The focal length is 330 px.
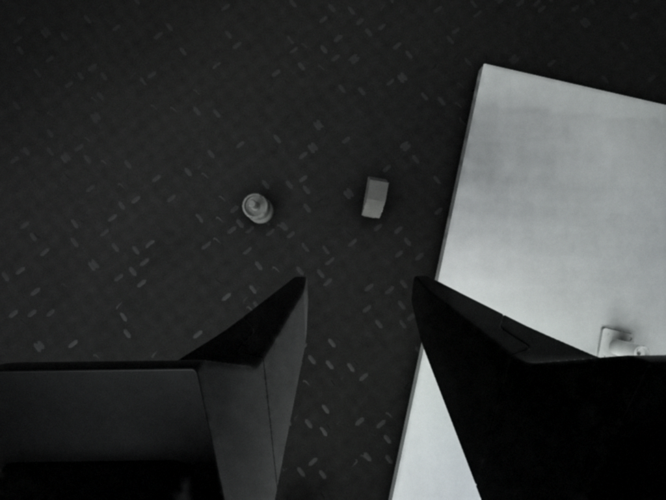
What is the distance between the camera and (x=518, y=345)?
6.4 cm

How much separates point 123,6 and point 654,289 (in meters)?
0.342

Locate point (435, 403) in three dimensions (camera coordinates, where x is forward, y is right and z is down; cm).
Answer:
(17.6, 5.5, 8.2)

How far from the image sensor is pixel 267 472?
6.6 centimetres

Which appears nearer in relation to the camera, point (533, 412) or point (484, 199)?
point (533, 412)

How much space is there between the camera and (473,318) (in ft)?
0.250

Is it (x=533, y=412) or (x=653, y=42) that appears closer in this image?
(x=533, y=412)

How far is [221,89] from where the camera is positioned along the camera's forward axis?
0.625 ft

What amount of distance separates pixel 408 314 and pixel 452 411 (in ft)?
0.333

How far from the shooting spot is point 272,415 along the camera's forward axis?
6.8 centimetres

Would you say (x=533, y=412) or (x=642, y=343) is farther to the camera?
(x=642, y=343)

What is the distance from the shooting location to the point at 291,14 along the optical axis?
0.194m

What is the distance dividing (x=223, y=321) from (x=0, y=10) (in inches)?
8.81

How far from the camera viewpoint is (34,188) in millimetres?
186

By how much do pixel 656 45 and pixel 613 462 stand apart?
0.266 metres

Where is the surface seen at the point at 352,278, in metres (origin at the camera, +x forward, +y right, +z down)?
(0.185, 0.011, 0.016)

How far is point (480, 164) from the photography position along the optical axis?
0.603 ft

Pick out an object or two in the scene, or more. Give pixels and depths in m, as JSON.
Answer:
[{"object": "small stepped cylinder", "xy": [259, 209], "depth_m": 0.174}]
